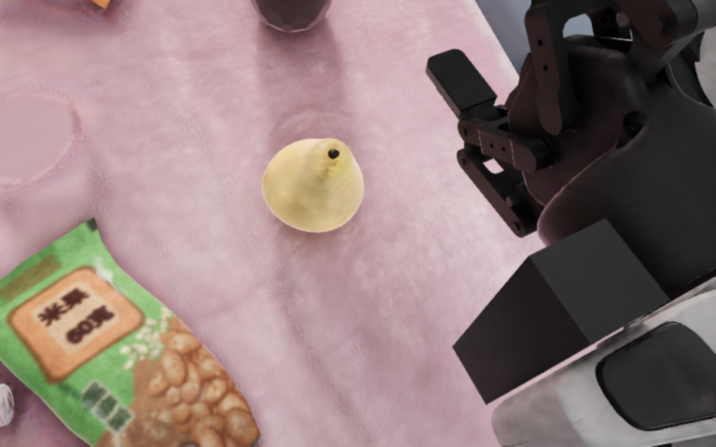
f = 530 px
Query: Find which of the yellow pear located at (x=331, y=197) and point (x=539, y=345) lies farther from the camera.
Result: Of the yellow pear located at (x=331, y=197) and point (x=539, y=345), the one sitting further away is the yellow pear located at (x=331, y=197).
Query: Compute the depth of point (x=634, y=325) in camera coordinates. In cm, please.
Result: The estimated depth of point (x=634, y=325) from the camera is 16.2 centimeters.
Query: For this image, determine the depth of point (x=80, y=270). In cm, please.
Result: The camera sees point (x=80, y=270) at a depth of 36.5 centimeters.
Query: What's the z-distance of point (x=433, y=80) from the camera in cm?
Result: The range from the camera to point (x=433, y=80) is 28.1 centimeters.
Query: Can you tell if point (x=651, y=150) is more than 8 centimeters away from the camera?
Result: yes
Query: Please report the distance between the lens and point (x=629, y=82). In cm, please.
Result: Judging by eye, point (x=629, y=82) is 17.0 centimeters from the camera.
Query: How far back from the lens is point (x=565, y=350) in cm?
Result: The z-distance from the camera to point (x=565, y=350) is 13.5 centimeters.
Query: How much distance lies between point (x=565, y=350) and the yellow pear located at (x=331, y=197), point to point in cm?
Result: The distance separating point (x=565, y=350) and the yellow pear located at (x=331, y=197) is roughly 24.9 centimeters.
